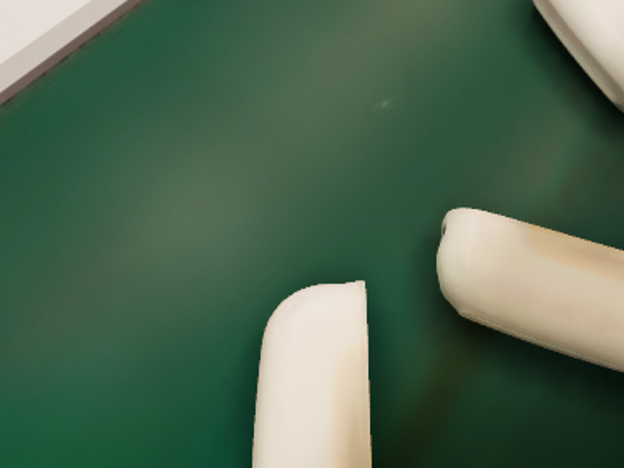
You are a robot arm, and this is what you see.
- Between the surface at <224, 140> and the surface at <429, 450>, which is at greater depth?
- The more distant is the surface at <224, 140>.
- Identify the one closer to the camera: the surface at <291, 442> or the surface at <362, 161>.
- The nearer one is the surface at <291, 442>.
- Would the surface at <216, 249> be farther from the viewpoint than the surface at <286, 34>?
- no
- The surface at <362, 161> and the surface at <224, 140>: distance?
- Around 7.1 cm.
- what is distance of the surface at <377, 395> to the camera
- It's 18.2 cm away.
